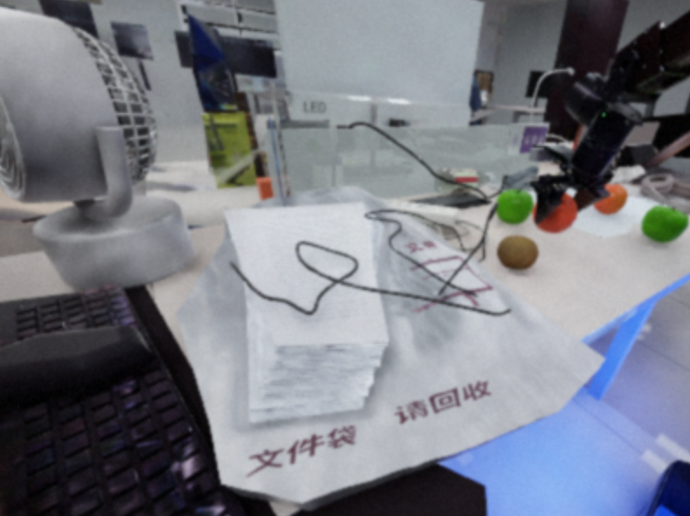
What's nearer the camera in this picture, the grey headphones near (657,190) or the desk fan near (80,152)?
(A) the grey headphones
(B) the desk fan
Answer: B
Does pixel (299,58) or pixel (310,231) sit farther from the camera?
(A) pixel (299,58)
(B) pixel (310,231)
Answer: A
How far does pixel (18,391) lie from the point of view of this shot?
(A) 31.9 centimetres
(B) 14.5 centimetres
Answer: A
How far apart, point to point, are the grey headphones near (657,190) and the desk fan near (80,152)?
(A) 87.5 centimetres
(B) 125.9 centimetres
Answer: B
